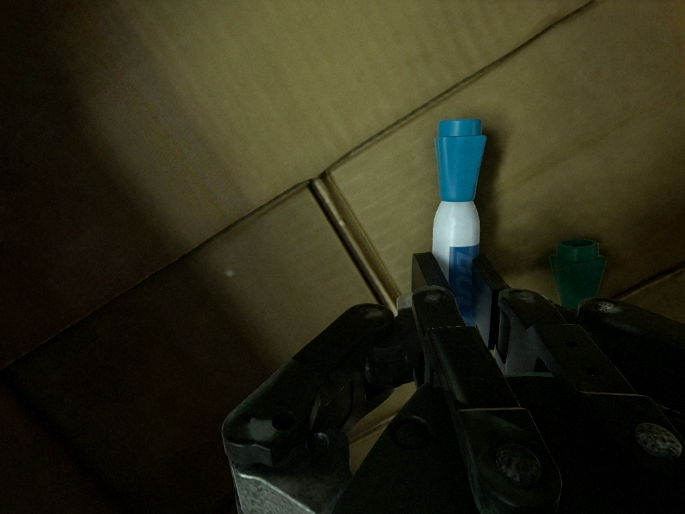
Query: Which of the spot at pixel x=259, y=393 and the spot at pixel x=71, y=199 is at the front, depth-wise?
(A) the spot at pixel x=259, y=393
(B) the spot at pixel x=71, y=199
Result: (A)
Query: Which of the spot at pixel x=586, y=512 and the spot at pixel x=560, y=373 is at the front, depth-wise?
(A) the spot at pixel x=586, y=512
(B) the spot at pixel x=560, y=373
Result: (A)
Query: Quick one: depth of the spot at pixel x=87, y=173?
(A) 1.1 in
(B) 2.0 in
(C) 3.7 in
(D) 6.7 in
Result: (D)
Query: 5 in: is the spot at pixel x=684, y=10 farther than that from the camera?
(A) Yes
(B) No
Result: (A)
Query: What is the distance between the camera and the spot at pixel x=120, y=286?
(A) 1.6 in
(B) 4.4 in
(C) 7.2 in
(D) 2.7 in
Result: (C)
